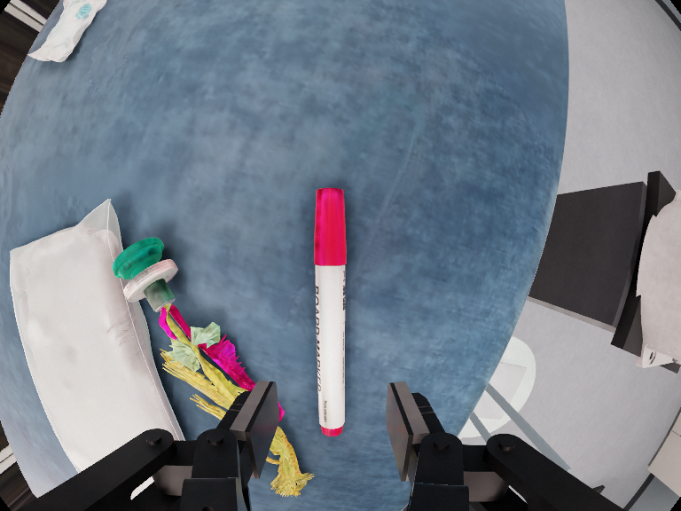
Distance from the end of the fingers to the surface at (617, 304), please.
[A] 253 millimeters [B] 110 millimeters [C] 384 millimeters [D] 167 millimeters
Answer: [A] 253 millimeters
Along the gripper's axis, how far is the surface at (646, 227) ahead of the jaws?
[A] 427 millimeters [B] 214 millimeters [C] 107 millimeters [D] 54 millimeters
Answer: [D] 54 millimeters
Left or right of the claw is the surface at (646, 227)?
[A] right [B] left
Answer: [A] right
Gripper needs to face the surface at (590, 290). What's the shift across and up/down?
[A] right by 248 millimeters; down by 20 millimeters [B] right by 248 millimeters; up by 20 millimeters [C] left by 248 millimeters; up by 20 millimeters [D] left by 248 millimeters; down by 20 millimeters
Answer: [B] right by 248 millimeters; up by 20 millimeters
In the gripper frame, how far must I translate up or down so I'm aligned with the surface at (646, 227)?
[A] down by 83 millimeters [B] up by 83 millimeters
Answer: [B] up by 83 millimeters
